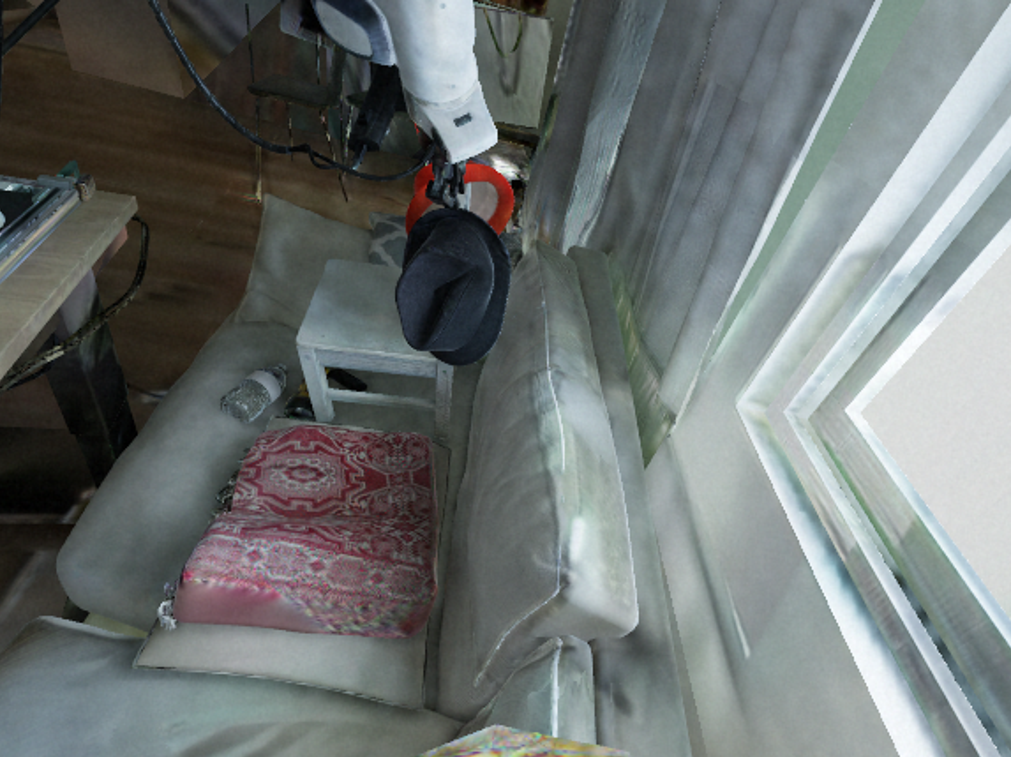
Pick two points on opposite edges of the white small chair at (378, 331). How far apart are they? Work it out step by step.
True size ≈ 30.1 cm
Edges: (369, 403), (387, 266)
Apparent size = √((387 − 369)² + (403 − 266)²) = 138 px
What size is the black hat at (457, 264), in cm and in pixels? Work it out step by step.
True size ≈ 26.2 cm
Edges: (437, 358), (470, 211)
Apparent size = √((470 − 437)² + (358 − 211)²) = 151 px
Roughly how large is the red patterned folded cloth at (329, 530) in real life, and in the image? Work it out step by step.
True size ≈ 34.3 cm
Edges: (208, 527), (437, 534)
Apparent size = √((437 − 208)² + (534 − 527)²) = 229 px
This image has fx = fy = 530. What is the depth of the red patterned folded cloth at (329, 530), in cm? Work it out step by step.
Distance = focal length × true size / apparent size = 530 × 34.3 / 229 = 79.4 cm
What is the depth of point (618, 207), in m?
1.406
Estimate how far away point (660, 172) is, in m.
1.248
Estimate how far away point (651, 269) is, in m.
1.146
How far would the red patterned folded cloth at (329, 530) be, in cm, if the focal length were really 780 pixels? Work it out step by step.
Distance = focal length × true size / apparent size = 780 × 34.3 / 229 = 116.8 cm
